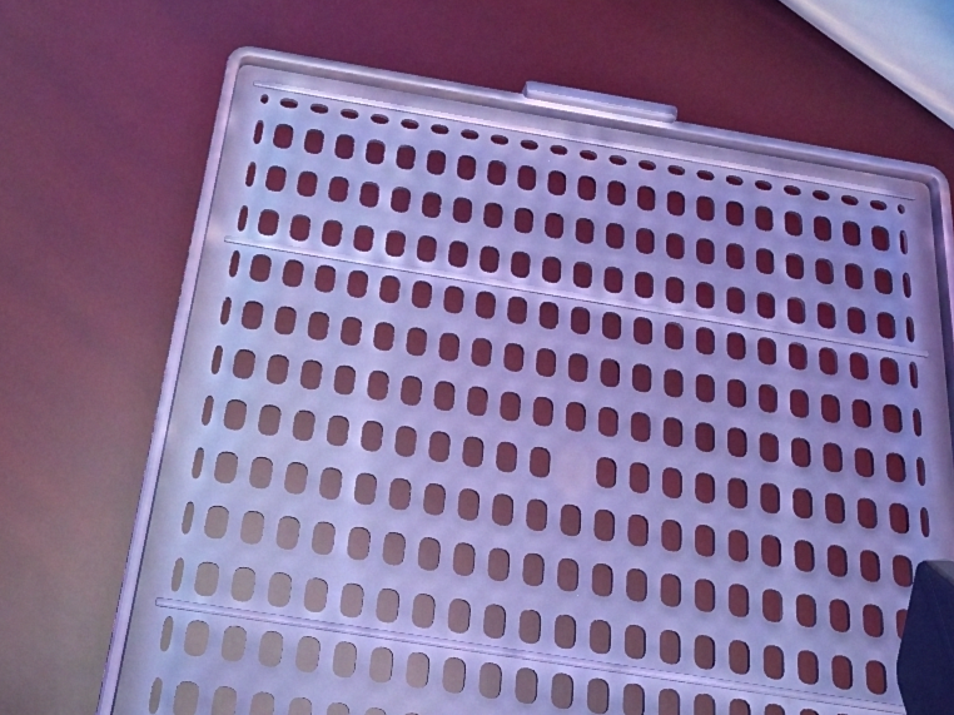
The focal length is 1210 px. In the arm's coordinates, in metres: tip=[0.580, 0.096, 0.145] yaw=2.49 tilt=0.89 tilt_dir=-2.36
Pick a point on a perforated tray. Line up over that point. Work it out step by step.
Perforated tray: at (541, 119)
Spot straight below the gripper: (316, 695)
Gap right in the image ≈ 0.045 m
Gap up in the image ≈ 0.108 m
Image right, in the arm's axes = (cos(yaw), sin(yaw)) = (cos(2.49), sin(2.49)) = (-0.795, 0.606)
Image up, in the arm's axes = (-sin(yaw), cos(yaw)) = (-0.606, -0.795)
Move = gap right × image right + gap up × image up = 0.045 × (-0.795, 0.606) + 0.108 × (-0.606, -0.795) = (-0.101, -0.059) m
Target = tip + move = (0.580, 0.096) + (-0.101, -0.059) = (0.479, 0.037) m
Length of the move = √((-0.101)² + (-0.059)²) = 0.117 m
Lined up to begin with (within 0.02 m)? 0.117 ≥ 0.02, so no
